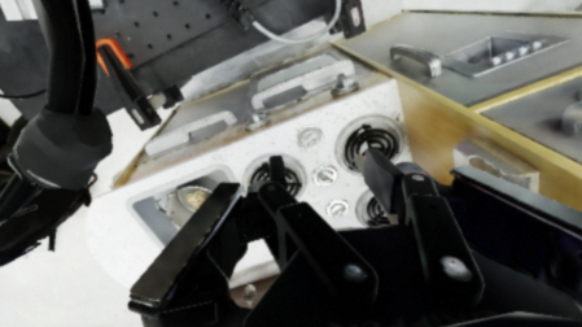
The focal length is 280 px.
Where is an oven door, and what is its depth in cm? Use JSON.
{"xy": [288, 86], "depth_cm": 62.5}
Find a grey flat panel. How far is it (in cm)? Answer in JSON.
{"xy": [481, 46], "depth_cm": 49.4}
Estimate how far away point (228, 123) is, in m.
0.662
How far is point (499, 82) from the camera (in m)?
0.365
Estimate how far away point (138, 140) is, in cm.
115.7
